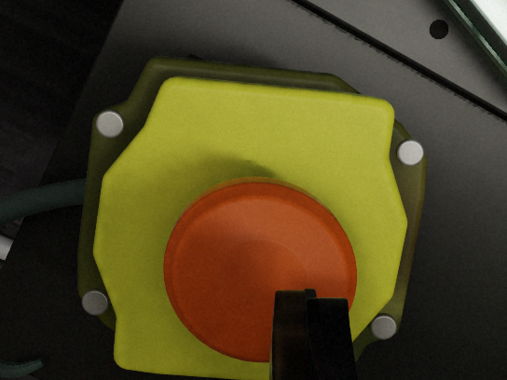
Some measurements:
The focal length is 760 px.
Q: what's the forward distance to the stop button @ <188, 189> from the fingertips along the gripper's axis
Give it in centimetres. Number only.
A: 5
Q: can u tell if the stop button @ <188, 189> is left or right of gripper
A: left
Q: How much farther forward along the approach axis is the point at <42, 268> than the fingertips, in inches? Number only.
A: 3
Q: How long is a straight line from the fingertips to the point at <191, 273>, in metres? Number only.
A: 0.03
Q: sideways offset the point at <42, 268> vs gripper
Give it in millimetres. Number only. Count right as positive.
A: -80
